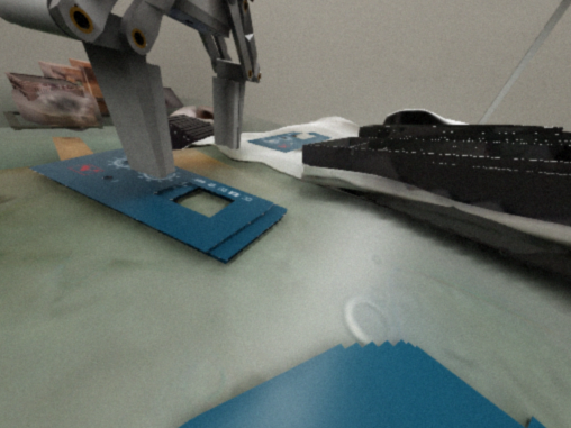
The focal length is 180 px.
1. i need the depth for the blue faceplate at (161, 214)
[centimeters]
I'd estimate 10.2 centimetres.
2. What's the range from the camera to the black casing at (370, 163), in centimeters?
Looks like 14.5 centimetres.
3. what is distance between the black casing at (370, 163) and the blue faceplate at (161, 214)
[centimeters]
My estimate is 14.8 centimetres.
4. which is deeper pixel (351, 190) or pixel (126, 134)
The farther one is pixel (351, 190).
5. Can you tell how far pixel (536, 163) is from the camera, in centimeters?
Close to 9.9 centimetres.
